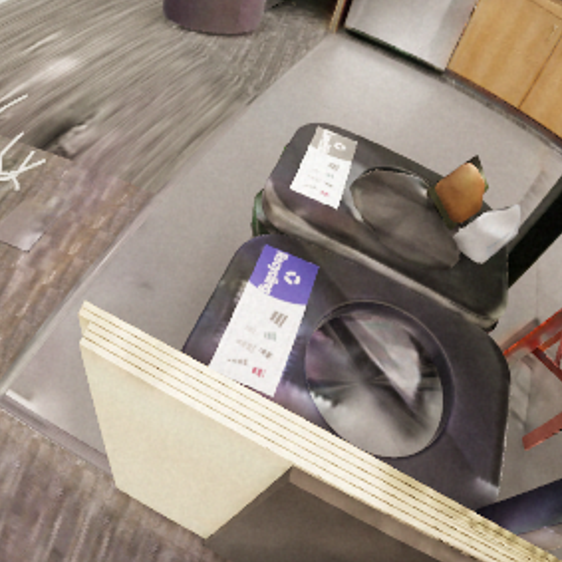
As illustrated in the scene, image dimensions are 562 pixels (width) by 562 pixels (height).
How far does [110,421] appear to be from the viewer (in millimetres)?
504

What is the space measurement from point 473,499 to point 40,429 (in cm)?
82.9

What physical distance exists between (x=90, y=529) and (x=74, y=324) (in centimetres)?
48.1

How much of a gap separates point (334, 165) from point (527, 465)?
3.210 ft

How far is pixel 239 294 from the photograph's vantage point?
55.2 cm

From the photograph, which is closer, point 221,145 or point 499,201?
point 221,145

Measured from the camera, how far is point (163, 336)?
1.069m

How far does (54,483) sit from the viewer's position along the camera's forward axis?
0.798 meters

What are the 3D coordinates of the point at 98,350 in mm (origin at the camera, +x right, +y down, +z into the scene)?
(-155, 57, 375)

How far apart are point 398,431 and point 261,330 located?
20.6cm

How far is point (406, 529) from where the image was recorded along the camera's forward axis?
35.5 cm

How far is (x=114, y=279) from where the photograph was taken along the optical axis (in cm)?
113.2

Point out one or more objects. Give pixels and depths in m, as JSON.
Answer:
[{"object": "black container", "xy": [435, 241], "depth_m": 0.678}]

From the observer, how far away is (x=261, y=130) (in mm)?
1678

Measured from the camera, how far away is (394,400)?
0.559 m

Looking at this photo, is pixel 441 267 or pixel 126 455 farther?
pixel 441 267

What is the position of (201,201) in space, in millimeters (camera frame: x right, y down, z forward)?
(-229, -239, 1372)

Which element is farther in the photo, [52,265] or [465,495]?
[52,265]
